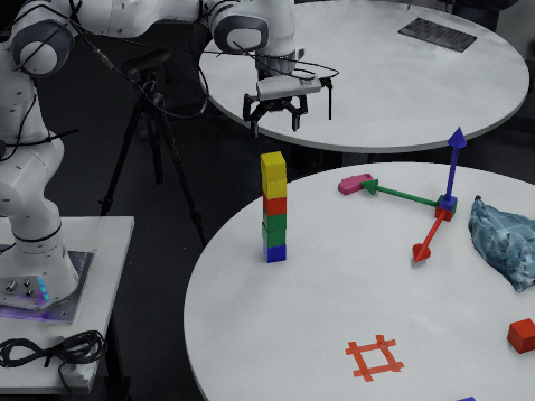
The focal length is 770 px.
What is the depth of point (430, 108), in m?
2.596
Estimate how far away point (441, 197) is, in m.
2.108
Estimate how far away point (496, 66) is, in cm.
284.0
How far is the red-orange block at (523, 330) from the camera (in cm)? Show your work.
Actual span ≈ 6.9 cm
Opposite edges: (520, 320), (529, 351)
Span in the image = √((529 − 520)² + (351 − 320)²) = 32 px
Depth = focal length × actual span / span in the image = 770 × 6.9 / 32 = 166.0 cm
